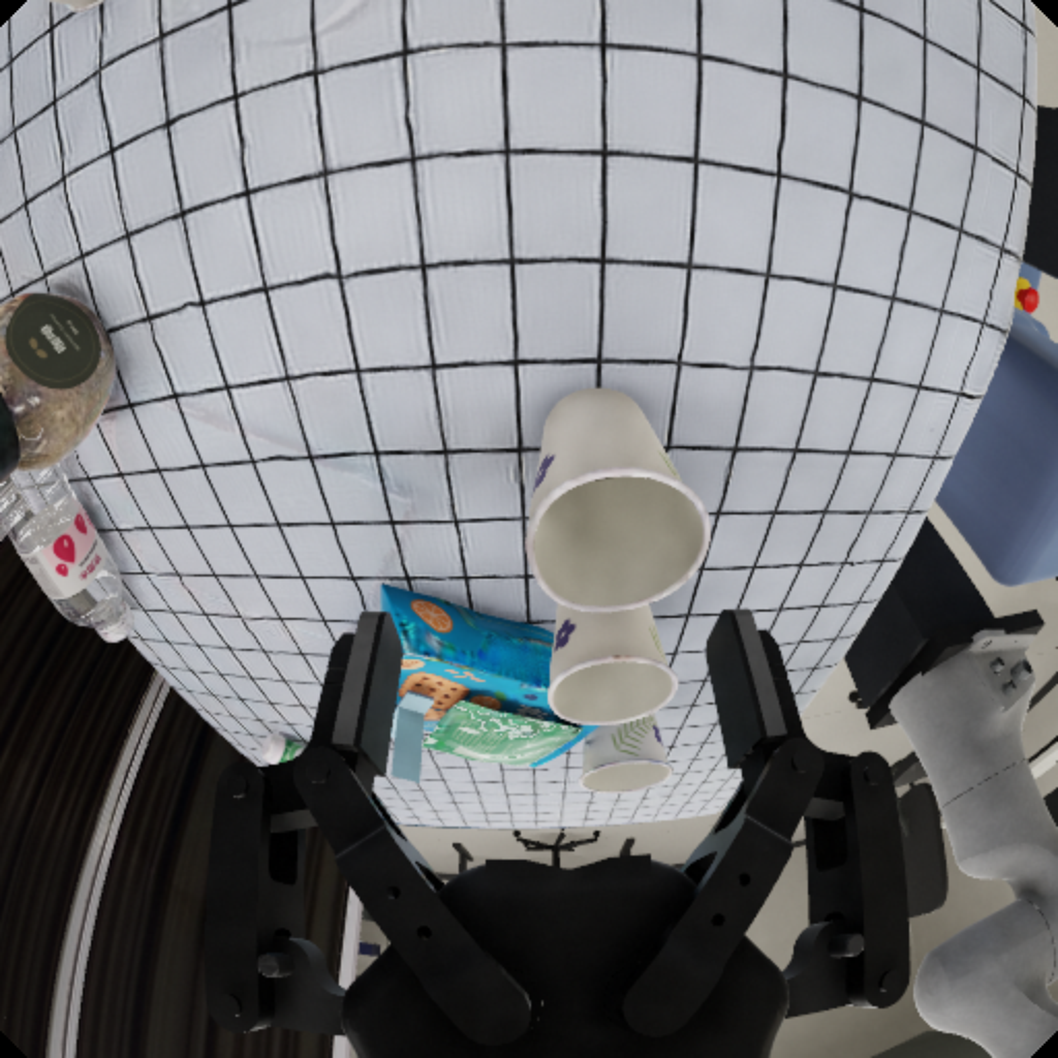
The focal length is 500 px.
Range to the jar seen at (63, 399)? Measure in m. -> About 0.158m.
The paper cup seen at (583, 548) — how wide is it in reality? Measure in m. -> About 0.064m.
What is the Euclidean distance between the food package seen at (519, 742) and the jar seen at (63, 399)? Measure in m. -> About 0.358m.
What size is the paper cup seen at (583, 548) along its longest edge? Measure in m. -> About 0.091m.
